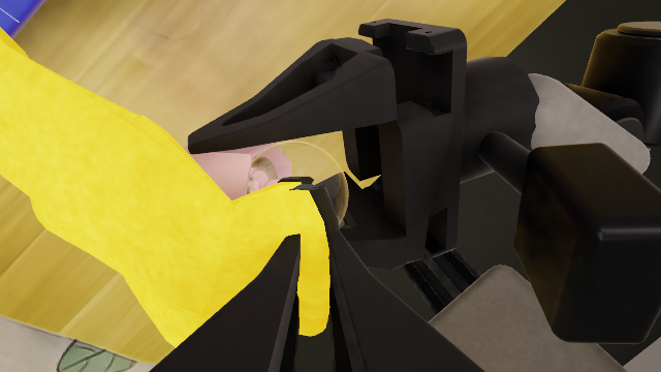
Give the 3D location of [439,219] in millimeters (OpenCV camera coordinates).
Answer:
(51, 16, 168)

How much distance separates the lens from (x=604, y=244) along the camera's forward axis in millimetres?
78

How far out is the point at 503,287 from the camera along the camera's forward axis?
0.422 m

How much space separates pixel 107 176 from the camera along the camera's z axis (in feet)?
0.331

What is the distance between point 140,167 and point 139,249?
0.024 meters

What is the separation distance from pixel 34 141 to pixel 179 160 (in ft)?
0.148

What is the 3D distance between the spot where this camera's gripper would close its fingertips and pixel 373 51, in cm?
7.5

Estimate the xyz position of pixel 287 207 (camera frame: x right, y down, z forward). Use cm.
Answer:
(-1.2, 0.6, 10.4)

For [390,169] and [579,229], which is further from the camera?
[390,169]

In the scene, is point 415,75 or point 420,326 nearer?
point 420,326

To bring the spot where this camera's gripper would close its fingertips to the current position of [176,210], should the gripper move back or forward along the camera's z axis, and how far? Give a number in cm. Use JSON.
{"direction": "back", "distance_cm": 2.0}

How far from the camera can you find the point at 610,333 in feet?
0.303

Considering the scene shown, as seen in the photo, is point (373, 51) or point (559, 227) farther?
point (373, 51)

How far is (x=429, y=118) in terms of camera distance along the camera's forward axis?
133mm

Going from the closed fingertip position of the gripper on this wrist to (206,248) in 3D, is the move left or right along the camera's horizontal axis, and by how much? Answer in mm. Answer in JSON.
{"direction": "left", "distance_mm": 28}

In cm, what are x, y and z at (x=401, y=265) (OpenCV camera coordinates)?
(3.2, 3.6, 16.2)

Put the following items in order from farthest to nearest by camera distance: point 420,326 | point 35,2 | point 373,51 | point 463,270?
point 463,270
point 35,2
point 373,51
point 420,326

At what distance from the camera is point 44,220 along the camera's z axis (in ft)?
0.520

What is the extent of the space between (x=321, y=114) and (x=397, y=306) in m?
0.076

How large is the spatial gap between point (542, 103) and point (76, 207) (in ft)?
0.591

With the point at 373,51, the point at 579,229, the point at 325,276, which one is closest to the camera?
the point at 579,229

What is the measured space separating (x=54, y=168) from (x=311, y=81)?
102 mm

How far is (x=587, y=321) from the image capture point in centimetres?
9.1

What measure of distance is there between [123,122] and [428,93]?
0.109 metres

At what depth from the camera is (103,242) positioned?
0.349 ft

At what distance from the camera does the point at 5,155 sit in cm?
10.7

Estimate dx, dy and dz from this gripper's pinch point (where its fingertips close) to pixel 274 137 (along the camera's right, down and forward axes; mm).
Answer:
(-15, -36, 13)
